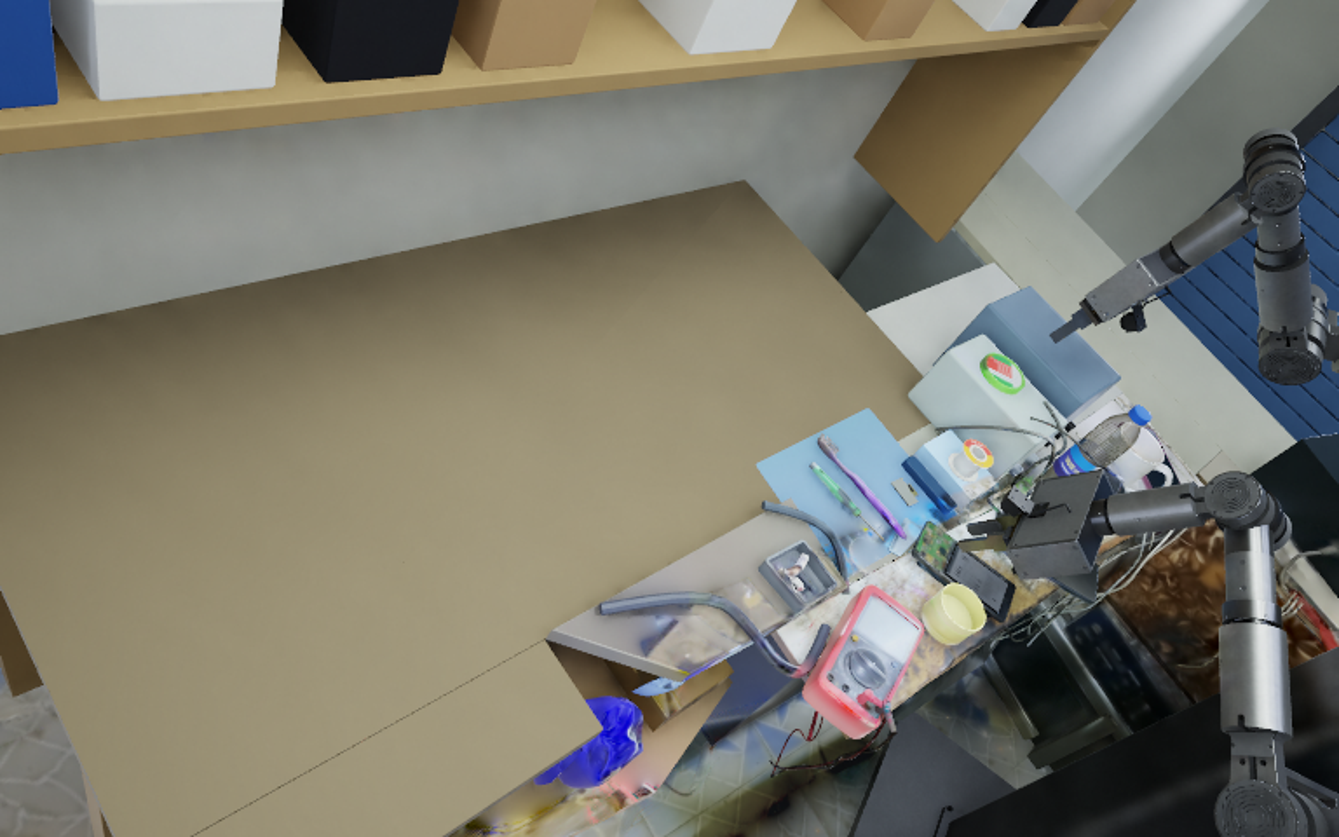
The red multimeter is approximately 0.09 metres in width.
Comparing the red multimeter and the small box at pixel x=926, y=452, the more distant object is the small box.
